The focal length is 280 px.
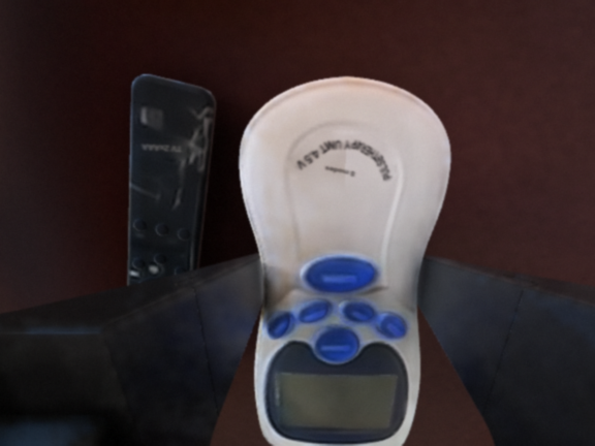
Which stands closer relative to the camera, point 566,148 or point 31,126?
point 566,148

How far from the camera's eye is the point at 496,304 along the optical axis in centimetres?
5.9

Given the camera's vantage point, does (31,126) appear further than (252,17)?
Yes

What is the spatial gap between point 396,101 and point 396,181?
0.021 metres

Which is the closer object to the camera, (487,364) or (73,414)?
(73,414)

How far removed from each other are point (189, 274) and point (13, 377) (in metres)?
0.033

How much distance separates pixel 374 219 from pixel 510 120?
0.344 feet

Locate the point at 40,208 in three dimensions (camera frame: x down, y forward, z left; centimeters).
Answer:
(-1.0, 20.2, 17.2)

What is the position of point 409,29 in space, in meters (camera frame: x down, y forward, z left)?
(-0.089, 0.124, -0.052)

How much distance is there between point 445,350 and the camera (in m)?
0.080

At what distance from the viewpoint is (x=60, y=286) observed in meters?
0.221

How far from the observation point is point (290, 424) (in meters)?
0.112

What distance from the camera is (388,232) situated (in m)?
0.082

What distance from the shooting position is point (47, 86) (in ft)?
0.551

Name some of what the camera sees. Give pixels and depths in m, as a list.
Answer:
- black remote (178, 193): 0.134 m

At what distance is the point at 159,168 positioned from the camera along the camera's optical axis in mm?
131

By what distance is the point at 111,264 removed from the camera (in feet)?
0.628
